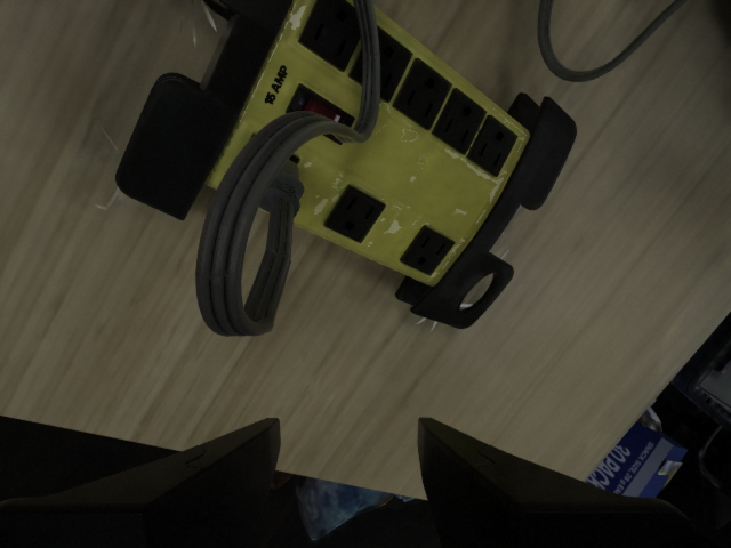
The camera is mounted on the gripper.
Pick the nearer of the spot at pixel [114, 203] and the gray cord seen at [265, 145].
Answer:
gray cord seen at [265, 145]
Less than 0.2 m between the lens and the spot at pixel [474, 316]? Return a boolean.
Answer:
False
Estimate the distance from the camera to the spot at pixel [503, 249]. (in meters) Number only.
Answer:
0.361
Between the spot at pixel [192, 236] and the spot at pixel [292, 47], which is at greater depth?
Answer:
spot at pixel [192, 236]
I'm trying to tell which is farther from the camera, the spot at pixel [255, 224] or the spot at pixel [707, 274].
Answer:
spot at pixel [707, 274]
